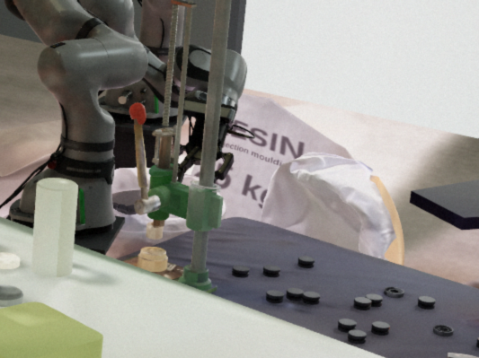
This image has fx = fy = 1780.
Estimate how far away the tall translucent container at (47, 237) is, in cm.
295.5
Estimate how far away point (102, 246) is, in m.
3.679
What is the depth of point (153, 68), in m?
4.073
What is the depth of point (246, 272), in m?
3.575
